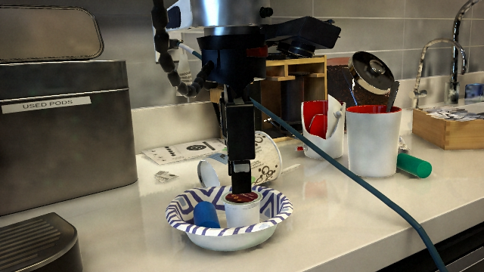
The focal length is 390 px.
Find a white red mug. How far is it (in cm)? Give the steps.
Position in the image: (378, 140)
Opposite edges: (347, 141), (398, 141)
Size in pixels = 398 - 347 = 51 px
Actual size ≈ 8.1 cm
Distance = focal length × actual size / size in pixels = 390 × 8.1 / 51 = 61.9 cm
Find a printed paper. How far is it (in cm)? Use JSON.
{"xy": [169, 153], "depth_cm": 86.2}
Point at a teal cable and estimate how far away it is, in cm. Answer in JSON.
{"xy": [309, 144], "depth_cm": 59.1}
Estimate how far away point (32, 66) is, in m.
0.556
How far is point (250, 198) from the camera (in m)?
0.456
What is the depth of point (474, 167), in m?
0.677
